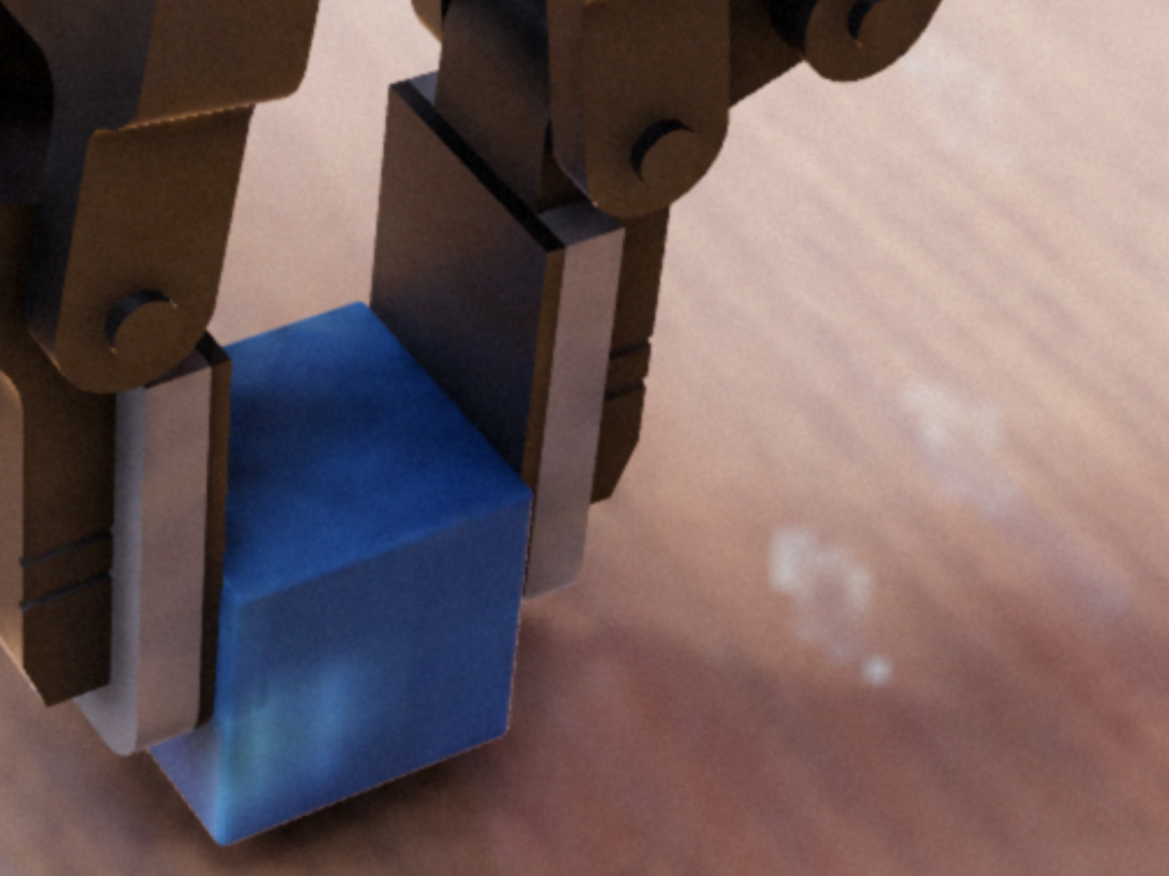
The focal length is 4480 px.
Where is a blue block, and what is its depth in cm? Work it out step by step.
Position in the image: (370, 523)
Endpoints: (314, 810), (400, 344)
Apparent span = sqrt((400 - 314)**2 + (810 - 344)**2) = 474 px
True span ~ 3.5 cm
Distance = focal length * true span / apparent span = 4480 * 3.5 / 474 = 33.1 cm
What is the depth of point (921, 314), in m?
0.394
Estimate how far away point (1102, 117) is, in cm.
42.0
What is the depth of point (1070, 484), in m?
0.378
